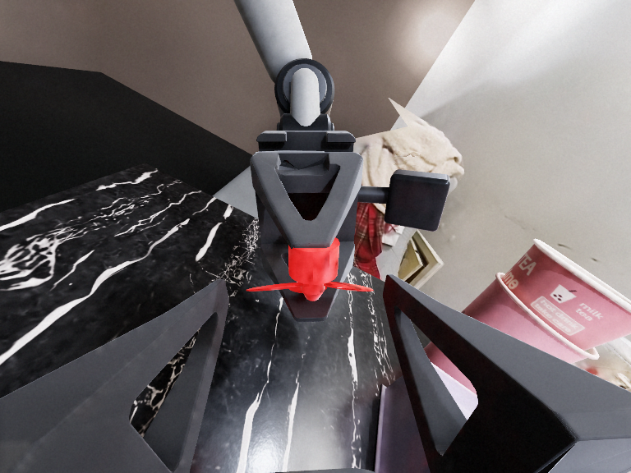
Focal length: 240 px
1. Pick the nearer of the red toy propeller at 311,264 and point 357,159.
Between the red toy propeller at 311,264 and point 357,159, the one more in the foreground is the red toy propeller at 311,264.
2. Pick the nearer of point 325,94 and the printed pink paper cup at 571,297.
Between point 325,94 and the printed pink paper cup at 571,297, the one more in the foreground is the printed pink paper cup at 571,297.
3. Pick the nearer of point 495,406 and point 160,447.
Between point 495,406 and point 160,447, the one more in the foreground is point 495,406.
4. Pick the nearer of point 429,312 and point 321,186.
Between point 429,312 and point 321,186, the one more in the foreground is point 429,312.
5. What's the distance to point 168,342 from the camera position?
Relative to the camera, point 168,342 sits at a depth of 6.7 cm.
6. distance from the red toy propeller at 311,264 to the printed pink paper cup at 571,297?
The printed pink paper cup at 571,297 lies at a distance from the red toy propeller at 311,264 of about 21.3 cm.
